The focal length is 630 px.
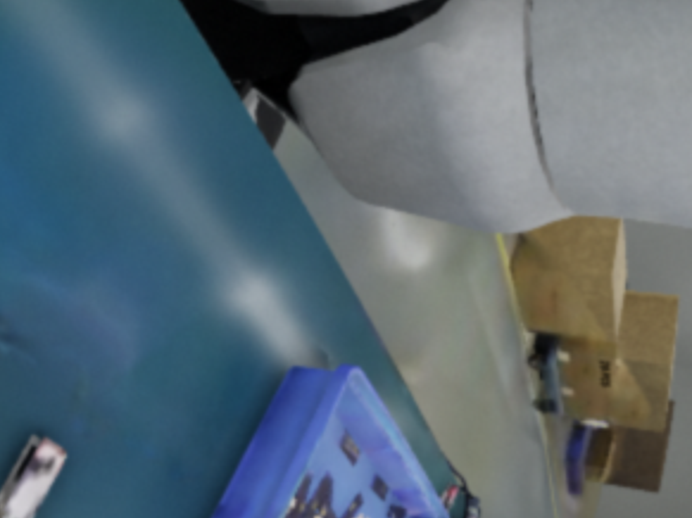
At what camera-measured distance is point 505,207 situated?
1.385ft

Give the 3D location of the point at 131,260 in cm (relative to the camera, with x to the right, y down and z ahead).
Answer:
(-9.3, -0.1, 26.4)

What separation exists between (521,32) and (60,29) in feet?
0.823

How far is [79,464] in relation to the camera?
23.8 cm

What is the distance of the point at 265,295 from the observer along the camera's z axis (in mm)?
345

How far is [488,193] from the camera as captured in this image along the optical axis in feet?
1.360

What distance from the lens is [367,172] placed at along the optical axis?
472 millimetres

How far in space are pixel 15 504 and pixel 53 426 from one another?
3.8cm

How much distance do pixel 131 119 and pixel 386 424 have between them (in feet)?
0.796

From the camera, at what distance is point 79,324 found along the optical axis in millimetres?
240

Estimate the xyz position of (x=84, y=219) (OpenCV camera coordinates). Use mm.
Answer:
(-106, -18, 241)

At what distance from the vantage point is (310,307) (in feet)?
1.258

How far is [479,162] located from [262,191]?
5.64 inches

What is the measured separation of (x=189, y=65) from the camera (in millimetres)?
289

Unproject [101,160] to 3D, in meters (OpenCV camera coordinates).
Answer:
(-0.101, -0.043, 0.247)

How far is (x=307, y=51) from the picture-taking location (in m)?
0.775
